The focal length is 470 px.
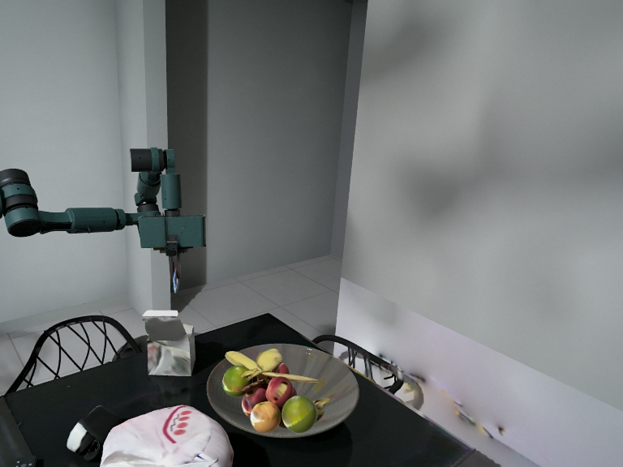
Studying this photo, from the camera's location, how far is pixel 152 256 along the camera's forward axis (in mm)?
2815

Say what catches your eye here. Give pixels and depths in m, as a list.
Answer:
- black wire chair [36, 354]: 1.395 m
- open cardboard box [174, 339]: 1.201 m
- round green fruit [295, 414]: 0.987 m

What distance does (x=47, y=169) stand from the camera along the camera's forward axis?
8.778ft

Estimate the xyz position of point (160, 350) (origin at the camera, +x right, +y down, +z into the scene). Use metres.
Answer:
(-0.390, 0.302, 1.214)

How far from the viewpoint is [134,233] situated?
2.954m

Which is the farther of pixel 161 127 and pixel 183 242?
pixel 161 127

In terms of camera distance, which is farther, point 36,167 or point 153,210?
point 36,167

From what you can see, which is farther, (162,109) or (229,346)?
(162,109)

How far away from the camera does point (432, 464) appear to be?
1008 millimetres

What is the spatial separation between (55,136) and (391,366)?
2.330 metres

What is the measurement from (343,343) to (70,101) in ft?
7.197

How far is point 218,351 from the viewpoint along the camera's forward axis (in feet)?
4.483

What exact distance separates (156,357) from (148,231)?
339mm

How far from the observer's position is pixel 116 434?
846 millimetres

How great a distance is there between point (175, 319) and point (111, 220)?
0.325m

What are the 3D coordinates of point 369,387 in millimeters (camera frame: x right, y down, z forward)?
(155, 410, 1255)

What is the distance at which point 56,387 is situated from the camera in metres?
1.159

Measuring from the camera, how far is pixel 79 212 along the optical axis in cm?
118.4
